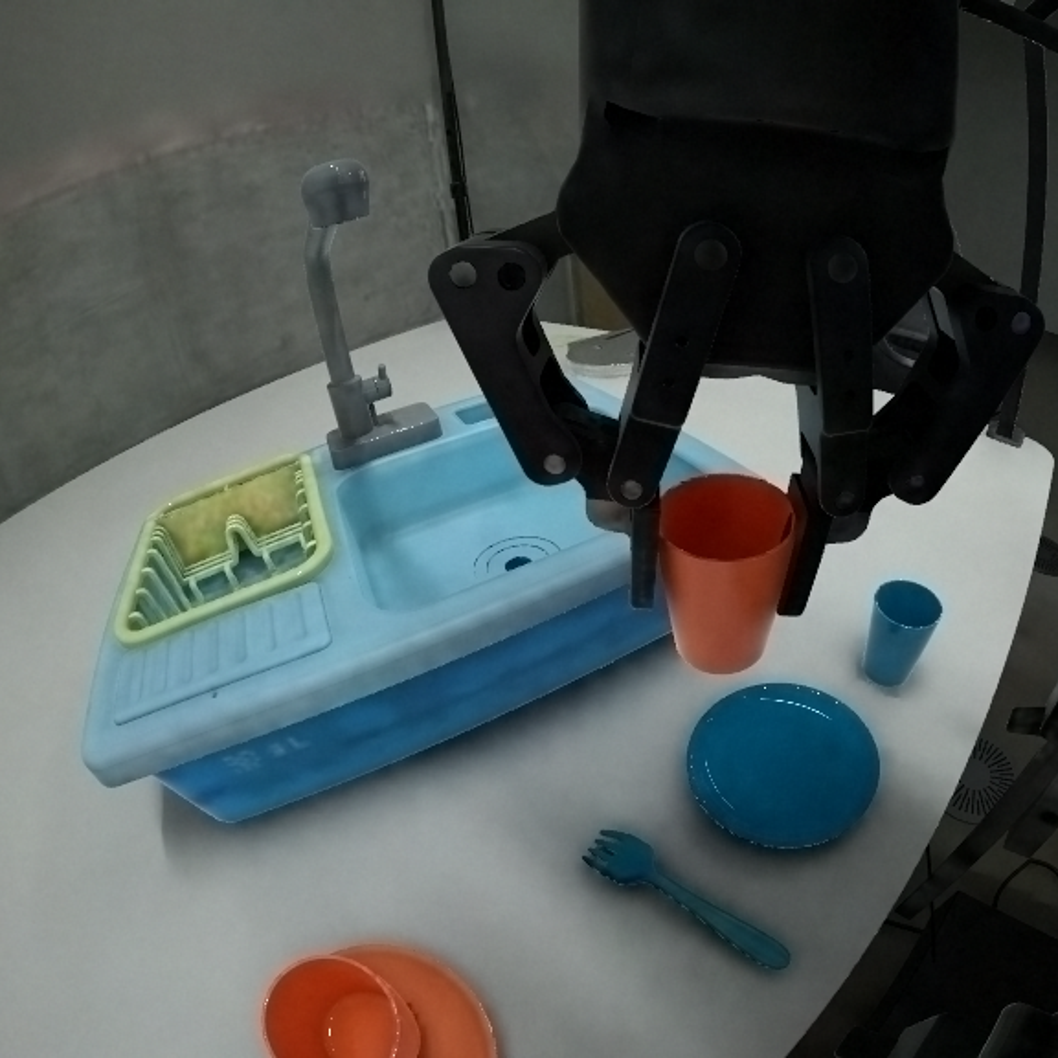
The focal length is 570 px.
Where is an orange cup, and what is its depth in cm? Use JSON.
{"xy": [706, 586], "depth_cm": 14.4}
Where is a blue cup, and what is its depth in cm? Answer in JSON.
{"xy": [911, 618], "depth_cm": 29.4}
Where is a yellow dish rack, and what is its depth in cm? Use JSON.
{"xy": [199, 540], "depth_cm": 34.9}
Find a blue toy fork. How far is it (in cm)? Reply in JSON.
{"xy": [632, 869], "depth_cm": 21.7}
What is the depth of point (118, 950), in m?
0.164
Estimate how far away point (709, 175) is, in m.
0.089
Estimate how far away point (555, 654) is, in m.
0.293
